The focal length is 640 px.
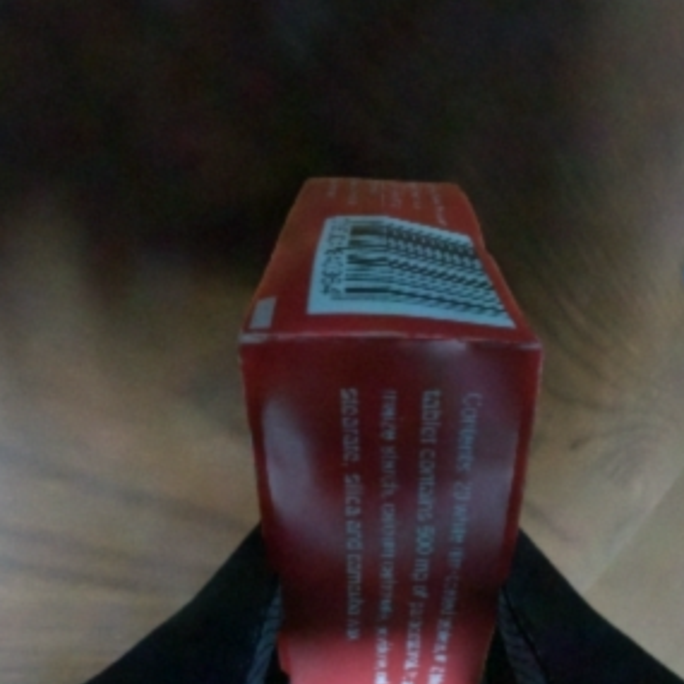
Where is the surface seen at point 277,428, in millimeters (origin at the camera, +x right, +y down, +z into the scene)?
(-7, 9, 64)

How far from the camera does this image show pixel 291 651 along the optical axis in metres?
0.080

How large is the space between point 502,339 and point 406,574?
33 mm

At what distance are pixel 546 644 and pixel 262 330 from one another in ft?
0.136

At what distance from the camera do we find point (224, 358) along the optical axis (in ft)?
0.453

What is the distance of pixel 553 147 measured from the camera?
170mm

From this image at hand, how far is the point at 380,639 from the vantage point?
3.12 inches

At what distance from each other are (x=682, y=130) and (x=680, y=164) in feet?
0.055

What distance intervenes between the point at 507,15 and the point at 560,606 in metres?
0.128

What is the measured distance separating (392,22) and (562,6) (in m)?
0.057

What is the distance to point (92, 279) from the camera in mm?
109

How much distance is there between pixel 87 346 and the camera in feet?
0.377

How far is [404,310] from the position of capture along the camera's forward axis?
62 millimetres

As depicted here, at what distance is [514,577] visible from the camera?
0.238 ft

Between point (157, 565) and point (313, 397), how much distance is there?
0.120 m

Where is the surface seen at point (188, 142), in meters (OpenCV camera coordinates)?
(-0.027, -0.035, 0.106)

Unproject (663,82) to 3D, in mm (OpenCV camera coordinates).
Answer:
(110, -90, 189)

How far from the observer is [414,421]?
6.4cm
